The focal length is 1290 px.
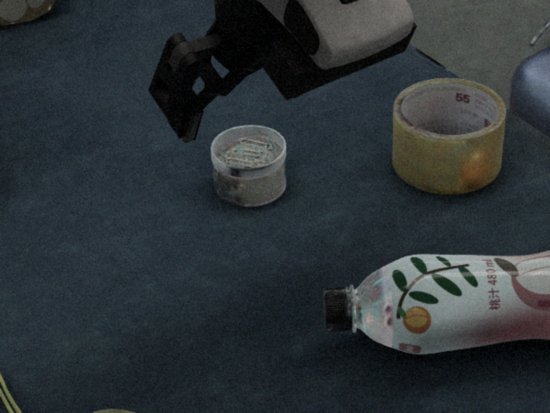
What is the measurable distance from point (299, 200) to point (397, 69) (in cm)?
21.5

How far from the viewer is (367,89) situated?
1.164 metres

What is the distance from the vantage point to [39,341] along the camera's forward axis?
3.019ft

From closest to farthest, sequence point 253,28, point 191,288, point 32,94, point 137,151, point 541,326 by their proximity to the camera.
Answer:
point 253,28 < point 541,326 < point 191,288 < point 137,151 < point 32,94

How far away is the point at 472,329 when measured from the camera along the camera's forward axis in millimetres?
860

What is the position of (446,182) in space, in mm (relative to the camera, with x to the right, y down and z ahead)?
(137, -19, 1029)

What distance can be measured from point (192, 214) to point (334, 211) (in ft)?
0.372

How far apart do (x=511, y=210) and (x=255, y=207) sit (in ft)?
0.667

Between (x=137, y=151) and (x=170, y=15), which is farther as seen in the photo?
(x=170, y=15)

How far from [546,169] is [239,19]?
1.234 ft

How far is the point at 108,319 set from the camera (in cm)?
93.5

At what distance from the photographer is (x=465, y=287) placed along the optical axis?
85.7 centimetres

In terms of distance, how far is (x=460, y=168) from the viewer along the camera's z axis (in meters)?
1.020

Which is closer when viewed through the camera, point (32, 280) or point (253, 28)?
point (253, 28)

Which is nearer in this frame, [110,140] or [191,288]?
[191,288]

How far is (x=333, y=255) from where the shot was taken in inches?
38.70

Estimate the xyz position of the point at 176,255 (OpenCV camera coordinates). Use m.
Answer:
(-0.076, 0.037, 0.990)

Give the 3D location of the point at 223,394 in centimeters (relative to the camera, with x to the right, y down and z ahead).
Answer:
(-3.5, 12.7, 87.3)

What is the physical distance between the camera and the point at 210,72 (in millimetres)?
845

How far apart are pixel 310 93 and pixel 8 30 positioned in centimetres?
32.2

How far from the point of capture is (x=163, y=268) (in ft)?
3.208

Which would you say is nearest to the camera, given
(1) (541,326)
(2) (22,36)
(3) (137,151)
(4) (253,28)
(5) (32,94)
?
(4) (253,28)

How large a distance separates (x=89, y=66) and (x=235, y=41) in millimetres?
427
